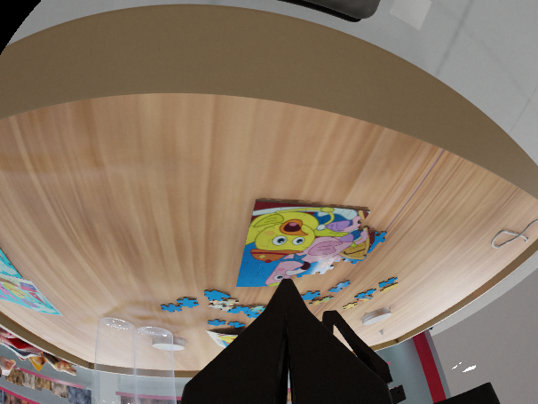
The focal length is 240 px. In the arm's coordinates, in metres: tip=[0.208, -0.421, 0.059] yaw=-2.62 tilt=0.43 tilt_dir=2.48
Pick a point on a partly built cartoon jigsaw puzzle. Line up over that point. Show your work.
Partly built cartoon jigsaw puzzle: at (335, 249)
Spot straight below the gripper: (274, 220)
Offset right in the image ~ 0.044 m
Offset up in the image ~ -0.042 m
Image right, in the arm's axes = (cos(yaw), sin(yaw)) = (cos(-2.62), sin(-2.62)) = (-0.867, -0.498)
Image up, in the arm's axes = (-sin(yaw), cos(yaw)) = (0.498, -0.867)
Move = offset right * image right + offset up * image up = 0.044 * (-0.867, -0.498) + (-0.042) * (0.498, -0.867) = (-0.059, 0.015) m
Goal = tip + move = (0.208, -0.421) + (-0.059, 0.015) = (0.149, -0.406) m
Distance to move = sqrt((-0.059)**2 + 0.015**2) = 0.061 m
Already lined up (within 0.02 m)? 0.061 >= 0.02, so no
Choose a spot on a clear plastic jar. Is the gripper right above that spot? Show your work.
Clear plastic jar: at (115, 334)
Spot straight below the gripper: (274, 220)
Offset right in the image ~ -0.206 m
Offset up in the image ~ -0.132 m
Image right, in the arm's axes = (cos(yaw), sin(yaw)) = (cos(-2.62), sin(-2.62)) = (-0.867, -0.498)
Image up, in the arm's axes = (-sin(yaw), cos(yaw)) = (0.498, -0.867)
Move = offset right * image right + offset up * image up = -0.206 * (-0.867, -0.498) + (-0.132) * (0.498, -0.867) = (0.113, 0.217) m
Goal = tip + move = (0.208, -0.421) + (0.113, 0.217) = (0.321, -0.204) m
Distance to move = sqrt(0.113**2 + 0.217**2) = 0.245 m
Lined up (within 0.02 m)? 0.245 >= 0.02, so no
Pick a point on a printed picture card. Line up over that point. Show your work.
Printed picture card: at (38, 301)
Spot straight below the gripper: (274, 220)
Offset right in the image ~ -0.313 m
Offset up in the image ~ -0.076 m
Image right, in the arm's axes = (cos(yaw), sin(yaw)) = (cos(-2.62), sin(-2.62)) = (-0.867, -0.498)
Image up, in the arm's axes = (-sin(yaw), cos(yaw)) = (0.498, -0.867)
Move = offset right * image right + offset up * image up = -0.313 * (-0.867, -0.498) + (-0.076) * (0.498, -0.867) = (0.234, 0.222) m
Goal = tip + move = (0.208, -0.421) + (0.234, 0.222) = (0.442, -0.199) m
Distance to move = sqrt(0.234**2 + 0.222**2) = 0.323 m
Already lined up (within 0.02 m)? 0.323 >= 0.02, so no
